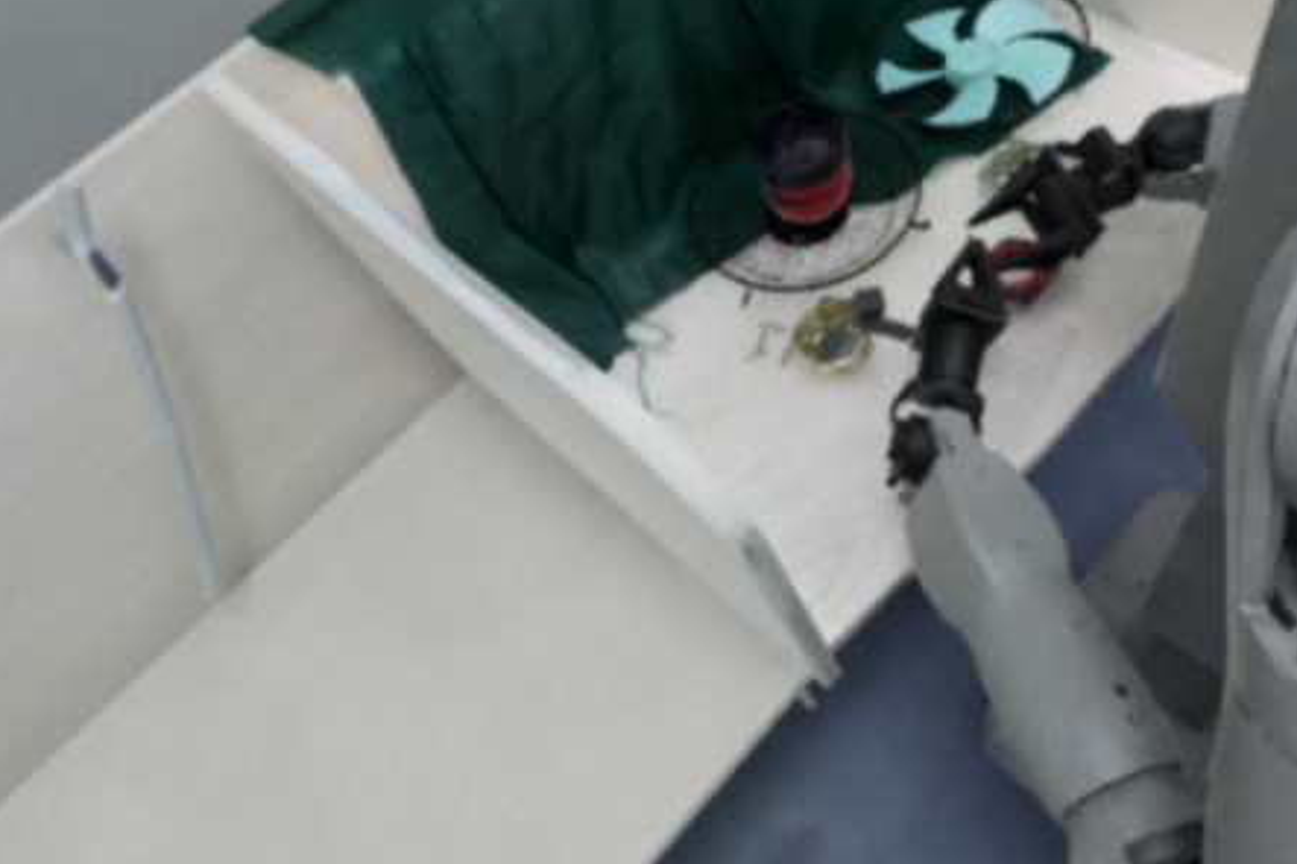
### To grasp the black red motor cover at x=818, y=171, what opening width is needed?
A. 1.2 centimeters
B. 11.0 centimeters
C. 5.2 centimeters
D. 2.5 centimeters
B

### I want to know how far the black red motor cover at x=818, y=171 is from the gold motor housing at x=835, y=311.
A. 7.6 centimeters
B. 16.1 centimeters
B

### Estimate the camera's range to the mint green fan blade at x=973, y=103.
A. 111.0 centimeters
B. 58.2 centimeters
A

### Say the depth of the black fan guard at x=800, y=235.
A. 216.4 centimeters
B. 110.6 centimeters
B

